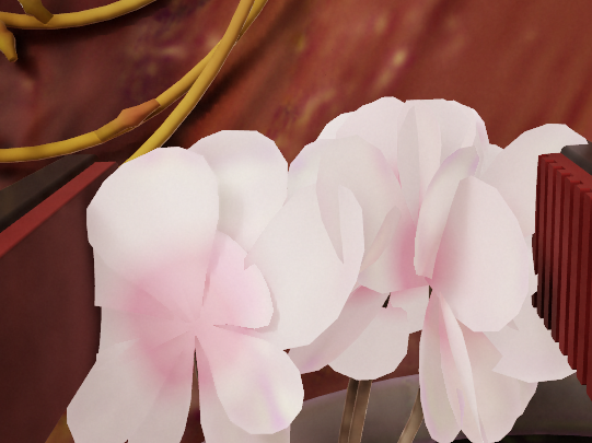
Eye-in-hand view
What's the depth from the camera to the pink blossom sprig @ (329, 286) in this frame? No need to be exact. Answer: about 0.10m
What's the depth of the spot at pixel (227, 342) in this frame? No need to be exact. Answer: about 0.11m
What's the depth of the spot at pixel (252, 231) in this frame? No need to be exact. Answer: about 0.11m
